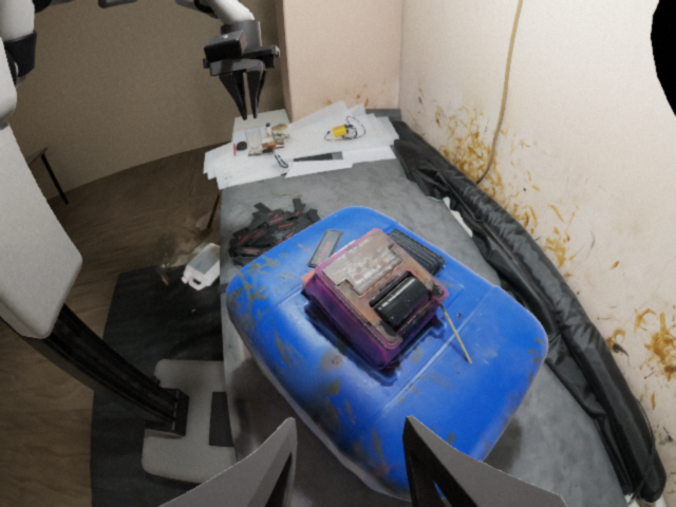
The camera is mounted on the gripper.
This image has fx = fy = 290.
For the purple box at x=363, y=302, give the up-or-down offset from the gripper's boresight in the wrist image. I need it in centimeters. Just the number. Count up as positive. Answer: 0.9
Estimate the left/right move needed to align the gripper with the purple box at x=363, y=302. I need it in centimeters. Just the number. Count left as positive. Answer: -1.5
Which is the shorter reach from the fingertips, the surface at x=405, y=505 or the surface at x=303, y=341? Answer: surface at x=303, y=341
Find: distance between gripper tips and the surface at x=492, y=454. I need it in centimeters. Just the number. Answer: 42.0
